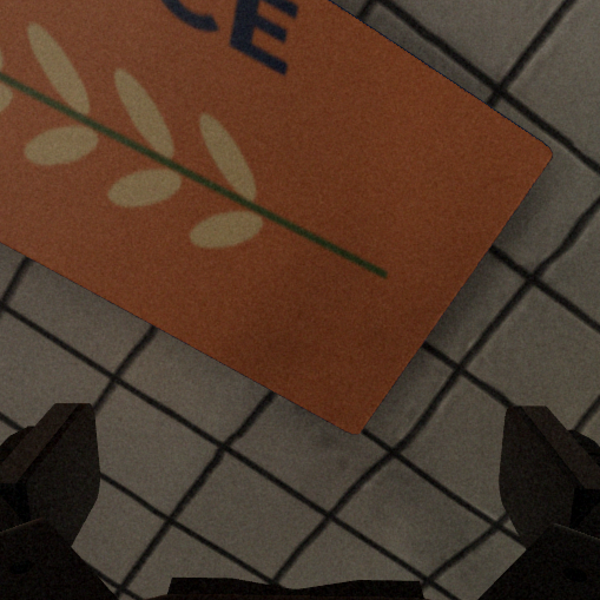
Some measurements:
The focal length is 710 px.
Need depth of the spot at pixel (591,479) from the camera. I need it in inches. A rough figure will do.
4 inches.
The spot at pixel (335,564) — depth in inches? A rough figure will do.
11 inches.
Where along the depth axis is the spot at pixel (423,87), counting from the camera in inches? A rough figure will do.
7 inches.
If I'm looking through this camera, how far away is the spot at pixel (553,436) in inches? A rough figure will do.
5 inches.
